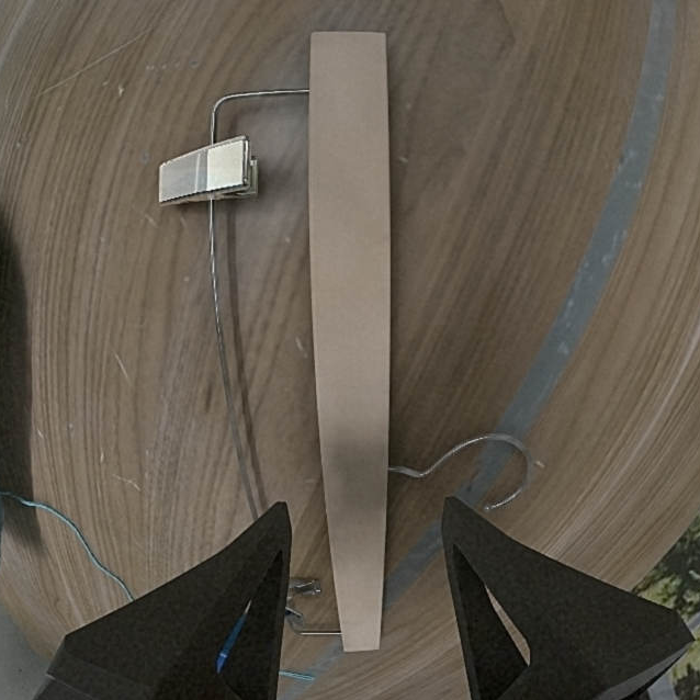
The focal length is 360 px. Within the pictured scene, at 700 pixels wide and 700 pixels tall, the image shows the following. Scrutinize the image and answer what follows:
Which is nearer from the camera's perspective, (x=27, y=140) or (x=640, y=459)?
(x=27, y=140)

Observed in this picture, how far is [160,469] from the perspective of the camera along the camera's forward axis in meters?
0.164

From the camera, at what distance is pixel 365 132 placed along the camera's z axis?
10.4 cm

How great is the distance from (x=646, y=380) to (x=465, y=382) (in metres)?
0.112

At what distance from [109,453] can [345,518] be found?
13.3 cm

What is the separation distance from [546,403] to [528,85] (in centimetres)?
14.4

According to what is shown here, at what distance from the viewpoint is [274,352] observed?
0.471 feet

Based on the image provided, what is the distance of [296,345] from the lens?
5.61 inches

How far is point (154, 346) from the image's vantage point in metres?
0.143

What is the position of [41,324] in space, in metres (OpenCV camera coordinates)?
(-0.162, -0.014, 0.139)

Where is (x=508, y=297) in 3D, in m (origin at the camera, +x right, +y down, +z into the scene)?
(0.065, -0.021, 0.136)

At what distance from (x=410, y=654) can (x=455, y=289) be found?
30.4 centimetres

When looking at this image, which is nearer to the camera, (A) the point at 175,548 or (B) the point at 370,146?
(B) the point at 370,146

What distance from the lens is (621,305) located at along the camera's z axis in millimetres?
136

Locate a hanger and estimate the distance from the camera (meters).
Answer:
(362, 301), 0.122 meters

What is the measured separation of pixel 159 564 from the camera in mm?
192

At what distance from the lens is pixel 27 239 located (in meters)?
0.125

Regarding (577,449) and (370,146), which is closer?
(370,146)
